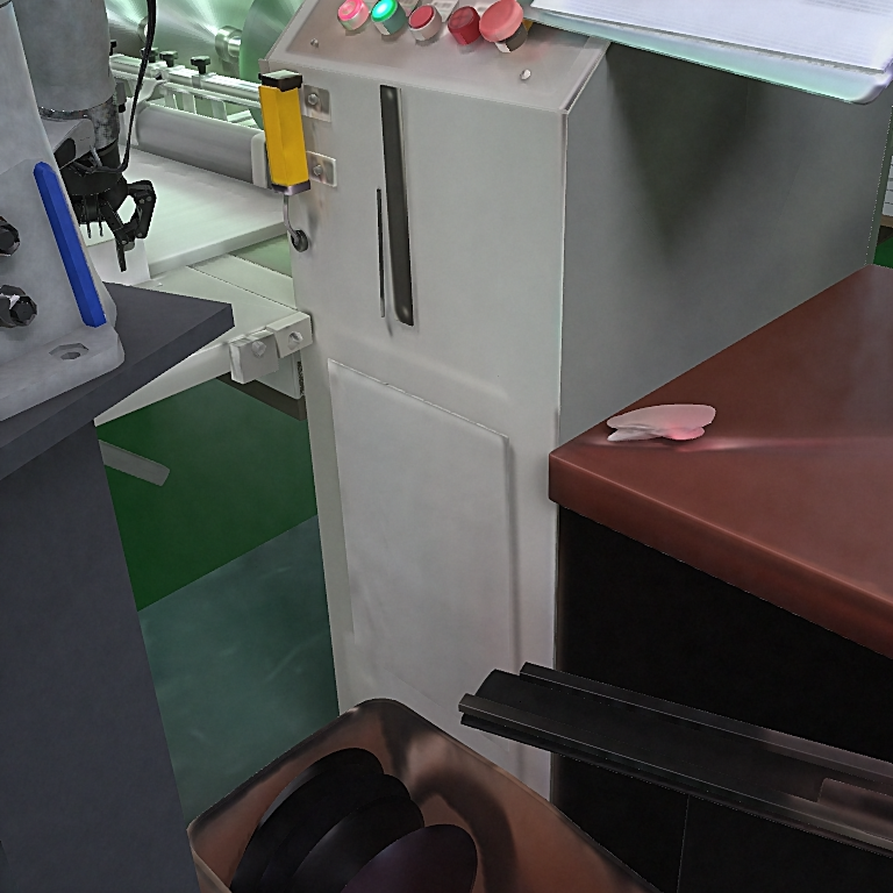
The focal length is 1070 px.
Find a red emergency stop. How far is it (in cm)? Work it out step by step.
Pixel: (495, 21)
Opposite edges: (483, 37), (517, 3)
Span in pixels = √((517 − 483)² + (37 − 3)²) = 48 px
Real span ≈ 3.8 cm
Distance = focal length × real span / span in pixels = 1070 × 3.8 / 48 = 84.7 cm
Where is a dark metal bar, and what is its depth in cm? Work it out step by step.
Pixel: (555, 701)
Opposite edges: (672, 789), (697, 709)
Span in pixels = √((697 − 672)² + (789 − 709)²) = 84 px
Real span ≈ 5.7 cm
Distance = focal length × real span / span in pixels = 1070 × 5.7 / 84 = 72.6 cm
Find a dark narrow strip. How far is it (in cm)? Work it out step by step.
Pixel: (400, 276)
Opposite edges: (390, 86), (402, 322)
Span in pixels = √((402 − 390)² + (322 − 86)²) = 236 px
Real span ≈ 23.0 cm
Distance = focal length × real span / span in pixels = 1070 × 23.0 / 236 = 104.3 cm
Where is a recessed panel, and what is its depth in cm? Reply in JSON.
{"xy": [394, 523], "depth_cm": 123.7}
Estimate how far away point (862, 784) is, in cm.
71.3
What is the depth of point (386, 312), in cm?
110.1
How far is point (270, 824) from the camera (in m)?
1.217
